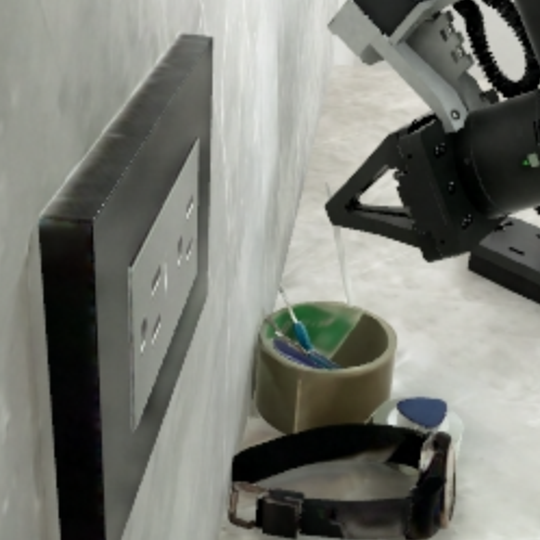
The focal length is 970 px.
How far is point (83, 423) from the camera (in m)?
0.18
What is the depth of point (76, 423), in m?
0.18
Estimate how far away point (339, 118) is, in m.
1.09
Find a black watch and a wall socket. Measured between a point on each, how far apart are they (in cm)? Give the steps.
Black watch: at (306, 450), depth ≈ 53.5 cm
Wall socket: at (107, 391), depth ≈ 18.3 cm
Gap across the image ≈ 7.8 cm
Depth gap = 53.5 - 18.3 = 35.2 cm
Total distance = sqrt(gap across the image^2 + depth gap^2) = sqrt(7.8^2 + 35.2^2) = 36.1 cm
